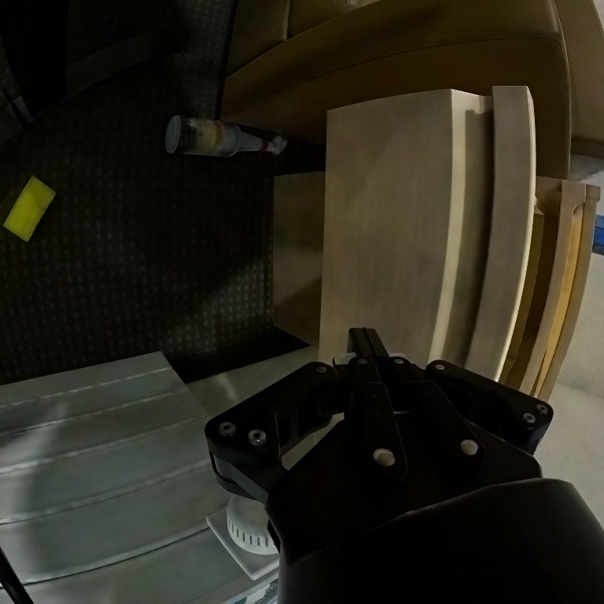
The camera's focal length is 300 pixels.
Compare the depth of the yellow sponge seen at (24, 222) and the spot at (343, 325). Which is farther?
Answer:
the yellow sponge seen at (24, 222)
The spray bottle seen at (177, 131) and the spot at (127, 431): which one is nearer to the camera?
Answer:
the spot at (127, 431)
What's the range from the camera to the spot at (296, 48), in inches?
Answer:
13.2in
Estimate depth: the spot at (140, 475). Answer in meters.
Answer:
0.245m
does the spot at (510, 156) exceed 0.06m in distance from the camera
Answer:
yes
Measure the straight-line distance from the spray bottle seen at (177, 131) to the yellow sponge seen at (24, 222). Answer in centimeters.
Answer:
35.9cm
